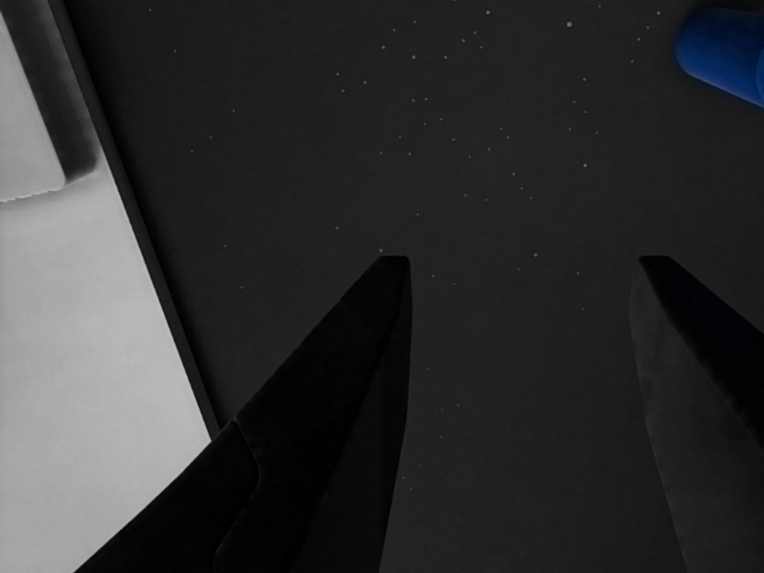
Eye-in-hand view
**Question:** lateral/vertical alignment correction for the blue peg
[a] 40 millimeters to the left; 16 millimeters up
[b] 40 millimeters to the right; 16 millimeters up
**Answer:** b

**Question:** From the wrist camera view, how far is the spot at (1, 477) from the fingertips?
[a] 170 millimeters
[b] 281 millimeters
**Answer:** a

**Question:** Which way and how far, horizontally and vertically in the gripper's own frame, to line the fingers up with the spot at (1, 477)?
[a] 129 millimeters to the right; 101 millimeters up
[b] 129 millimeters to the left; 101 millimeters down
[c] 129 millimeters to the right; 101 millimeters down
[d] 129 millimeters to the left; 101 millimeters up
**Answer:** b

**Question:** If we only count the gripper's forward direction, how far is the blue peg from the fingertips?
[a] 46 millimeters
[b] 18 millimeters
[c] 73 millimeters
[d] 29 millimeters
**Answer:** a

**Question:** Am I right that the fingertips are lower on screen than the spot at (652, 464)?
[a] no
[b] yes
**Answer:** a

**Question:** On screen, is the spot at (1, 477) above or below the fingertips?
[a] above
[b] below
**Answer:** b

